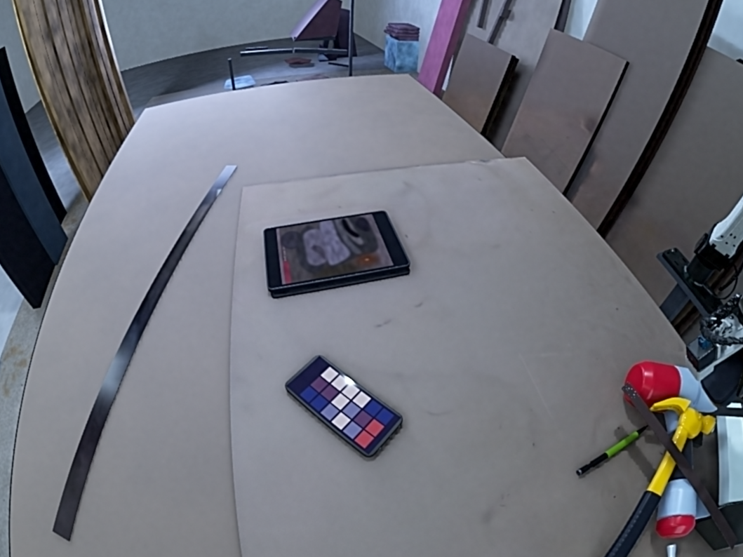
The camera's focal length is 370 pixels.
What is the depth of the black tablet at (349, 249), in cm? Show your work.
True size ≈ 25.6 cm
Edge pixels: (265, 264), (400, 241)
Size in the image = √((400 - 265)² + (264 - 241)²) = 137 px
Distance from the camera = focal length × true size / size in the image = 370 × 25.6 / 137 = 69.1 cm
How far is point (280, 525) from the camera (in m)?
0.336
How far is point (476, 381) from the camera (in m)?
0.499
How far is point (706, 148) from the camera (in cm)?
95.7
